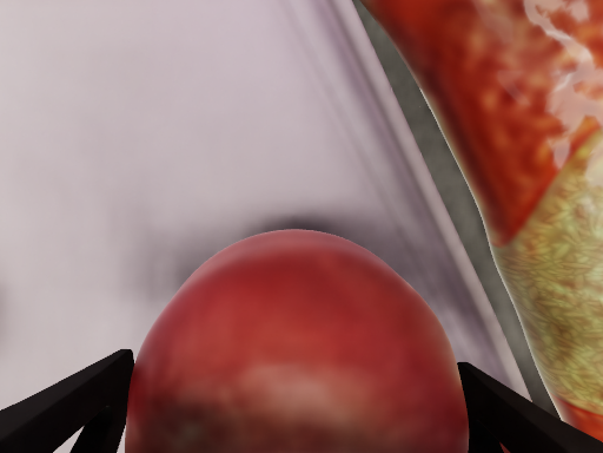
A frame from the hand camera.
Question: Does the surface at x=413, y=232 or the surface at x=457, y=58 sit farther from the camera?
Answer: the surface at x=413, y=232

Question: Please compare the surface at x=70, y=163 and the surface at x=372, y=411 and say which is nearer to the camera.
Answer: the surface at x=372, y=411

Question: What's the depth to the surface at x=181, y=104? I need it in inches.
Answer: 4.4 inches

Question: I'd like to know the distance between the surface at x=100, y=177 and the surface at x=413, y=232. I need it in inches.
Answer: 3.8 inches

